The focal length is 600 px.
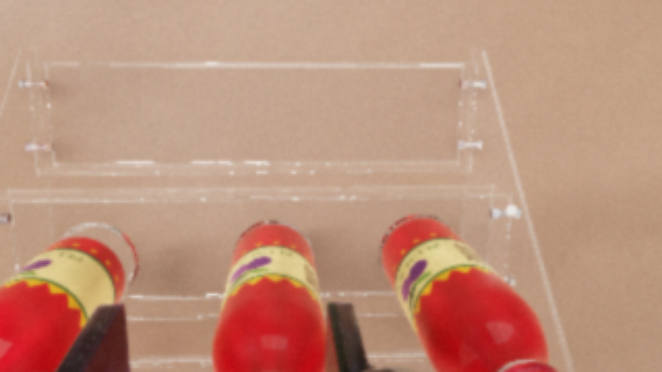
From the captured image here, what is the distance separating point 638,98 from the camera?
44.8cm

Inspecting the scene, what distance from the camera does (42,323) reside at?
0.231 meters

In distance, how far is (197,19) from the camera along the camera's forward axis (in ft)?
1.347

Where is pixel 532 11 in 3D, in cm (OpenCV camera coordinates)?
(14.0, -12.2, 42.9)

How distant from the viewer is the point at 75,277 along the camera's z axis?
10.80 inches

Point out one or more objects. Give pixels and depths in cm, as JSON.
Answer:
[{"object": "red bottle", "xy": [425, 263], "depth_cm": 29.2}]

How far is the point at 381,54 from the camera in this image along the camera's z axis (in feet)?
1.397

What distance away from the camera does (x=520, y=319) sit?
23.1 centimetres

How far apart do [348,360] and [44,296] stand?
0.562 ft

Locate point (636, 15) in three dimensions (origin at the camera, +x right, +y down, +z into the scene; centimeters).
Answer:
(21.5, -12.0, 43.6)

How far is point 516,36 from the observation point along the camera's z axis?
0.431 meters

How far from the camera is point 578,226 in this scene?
0.463m
